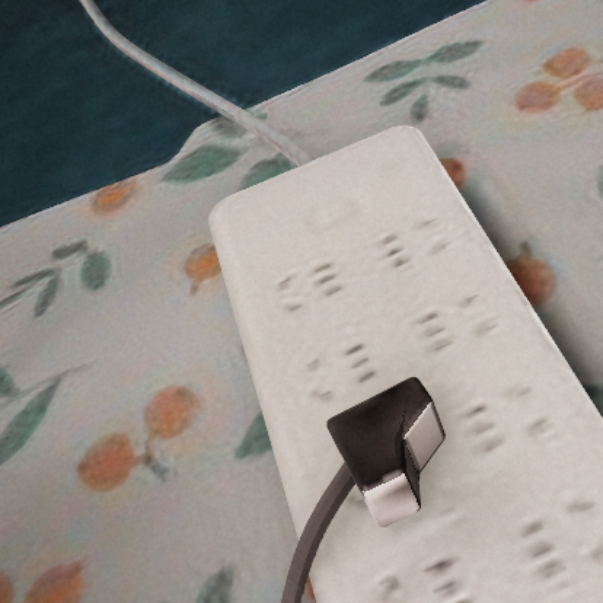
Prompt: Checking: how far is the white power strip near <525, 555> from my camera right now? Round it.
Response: 24 centimetres

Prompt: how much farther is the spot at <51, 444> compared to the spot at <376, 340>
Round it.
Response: 6 centimetres

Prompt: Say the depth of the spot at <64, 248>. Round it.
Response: 44 centimetres

